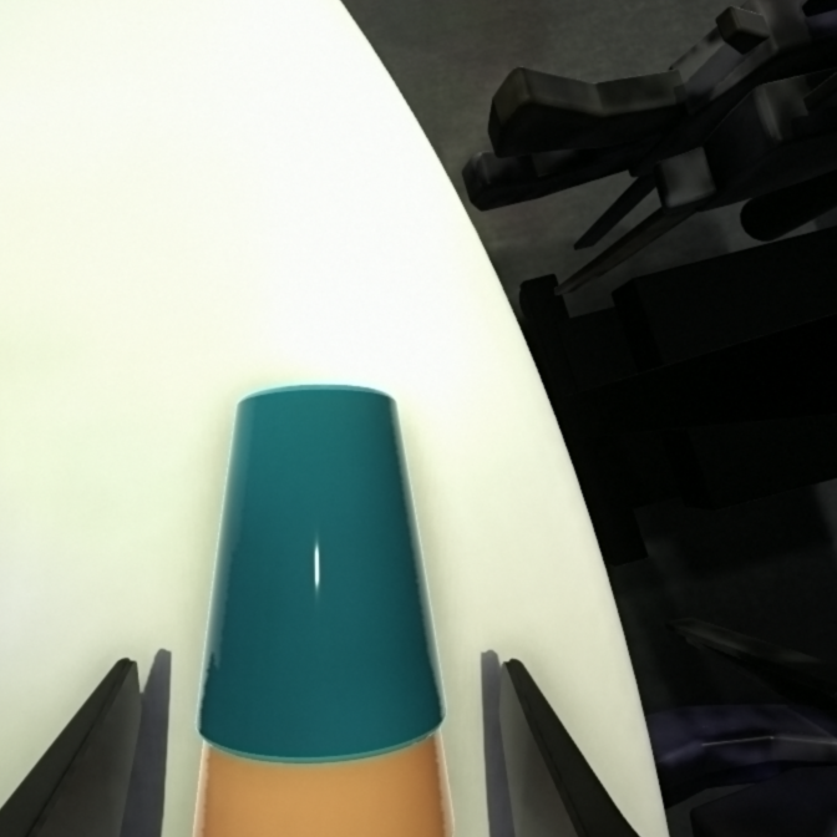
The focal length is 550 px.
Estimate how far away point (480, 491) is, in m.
0.12
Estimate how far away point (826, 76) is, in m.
0.16
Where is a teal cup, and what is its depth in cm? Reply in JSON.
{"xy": [312, 690], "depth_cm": 7.5}
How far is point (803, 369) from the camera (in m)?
0.51
